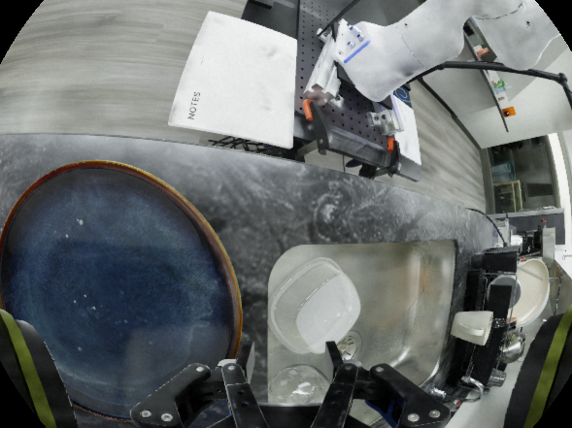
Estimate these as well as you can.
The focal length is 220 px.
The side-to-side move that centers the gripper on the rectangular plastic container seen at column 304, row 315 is 2.3cm right.
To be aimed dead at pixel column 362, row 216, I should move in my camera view up.
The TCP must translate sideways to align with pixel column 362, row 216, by 9.2cm right.
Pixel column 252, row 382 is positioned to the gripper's left.
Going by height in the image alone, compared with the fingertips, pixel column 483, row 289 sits higher.
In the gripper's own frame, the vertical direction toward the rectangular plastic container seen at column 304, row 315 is down.
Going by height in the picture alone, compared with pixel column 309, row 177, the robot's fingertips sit lower.
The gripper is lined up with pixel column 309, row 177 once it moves 2.1cm right and 15.2cm up.
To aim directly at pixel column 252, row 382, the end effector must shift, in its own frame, down.
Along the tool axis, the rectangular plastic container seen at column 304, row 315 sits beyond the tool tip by 17.6cm.
